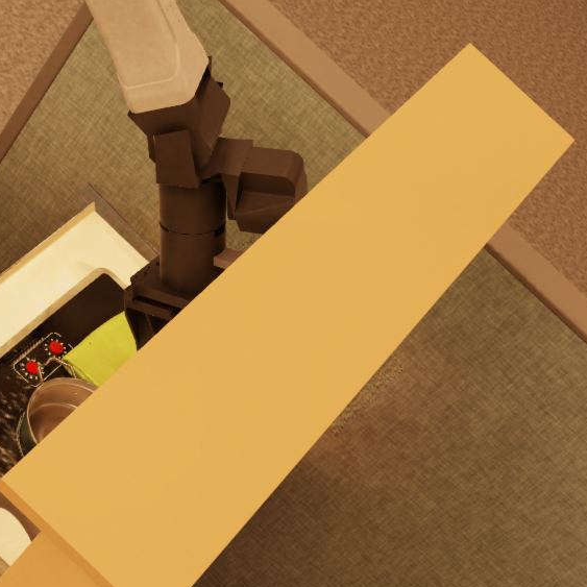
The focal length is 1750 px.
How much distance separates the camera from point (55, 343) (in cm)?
157.1

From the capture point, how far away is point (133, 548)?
3.081 feet

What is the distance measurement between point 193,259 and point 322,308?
35.4cm

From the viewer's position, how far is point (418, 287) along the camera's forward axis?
3.918 ft

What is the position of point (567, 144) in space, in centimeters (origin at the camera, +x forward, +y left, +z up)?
(139.4, -21.5, 11.7)

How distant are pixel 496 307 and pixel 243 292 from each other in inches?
22.82

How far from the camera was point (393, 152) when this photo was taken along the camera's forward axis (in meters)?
1.27

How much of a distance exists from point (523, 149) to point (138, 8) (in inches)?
12.35

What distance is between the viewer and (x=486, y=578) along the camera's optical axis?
70.93 inches

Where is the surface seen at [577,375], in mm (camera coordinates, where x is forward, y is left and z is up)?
(1631, -261, -76)

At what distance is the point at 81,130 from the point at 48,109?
4.2 centimetres

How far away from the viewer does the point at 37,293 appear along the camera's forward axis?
5.259 feet

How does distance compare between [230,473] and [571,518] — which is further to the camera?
[571,518]

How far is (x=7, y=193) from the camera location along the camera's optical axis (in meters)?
1.86

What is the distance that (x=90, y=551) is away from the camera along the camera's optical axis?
923 mm

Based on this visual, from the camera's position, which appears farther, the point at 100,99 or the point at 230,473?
the point at 100,99

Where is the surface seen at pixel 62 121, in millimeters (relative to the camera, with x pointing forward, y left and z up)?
(1779, 235, 175)

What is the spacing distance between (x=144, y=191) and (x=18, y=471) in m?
0.87

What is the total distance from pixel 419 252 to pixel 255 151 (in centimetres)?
26.6

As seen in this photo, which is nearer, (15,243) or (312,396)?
(312,396)

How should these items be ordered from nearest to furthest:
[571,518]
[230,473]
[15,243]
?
[230,473] → [571,518] → [15,243]

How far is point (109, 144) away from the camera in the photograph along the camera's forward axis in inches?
69.42

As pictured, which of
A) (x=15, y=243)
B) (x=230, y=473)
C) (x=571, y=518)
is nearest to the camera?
(x=230, y=473)
